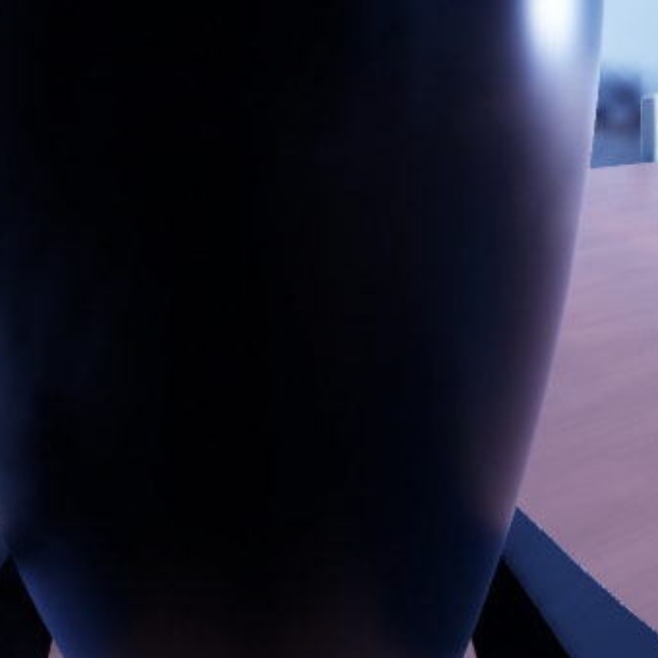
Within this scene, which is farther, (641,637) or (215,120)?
(641,637)

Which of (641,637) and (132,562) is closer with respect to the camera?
(132,562)

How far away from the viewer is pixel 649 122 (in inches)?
25.28

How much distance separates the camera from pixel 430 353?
0.127 feet

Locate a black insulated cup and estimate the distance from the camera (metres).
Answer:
(351, 68), 0.028 metres

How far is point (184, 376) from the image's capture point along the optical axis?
3.5 centimetres

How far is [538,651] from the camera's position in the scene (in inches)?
2.98

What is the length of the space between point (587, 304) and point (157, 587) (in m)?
0.38

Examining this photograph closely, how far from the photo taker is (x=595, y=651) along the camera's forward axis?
0.07m

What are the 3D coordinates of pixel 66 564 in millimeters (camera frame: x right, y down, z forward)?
(-21, 20, 49)

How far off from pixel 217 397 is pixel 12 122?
0.060 ft

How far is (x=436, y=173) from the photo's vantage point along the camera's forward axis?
3.2 cm

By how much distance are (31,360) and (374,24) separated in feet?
0.09

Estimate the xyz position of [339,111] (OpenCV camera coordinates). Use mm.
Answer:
(1, -10, 29)

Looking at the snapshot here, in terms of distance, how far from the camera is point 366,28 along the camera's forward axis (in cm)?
2.7

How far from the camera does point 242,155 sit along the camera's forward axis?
29 mm

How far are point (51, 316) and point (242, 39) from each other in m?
0.02
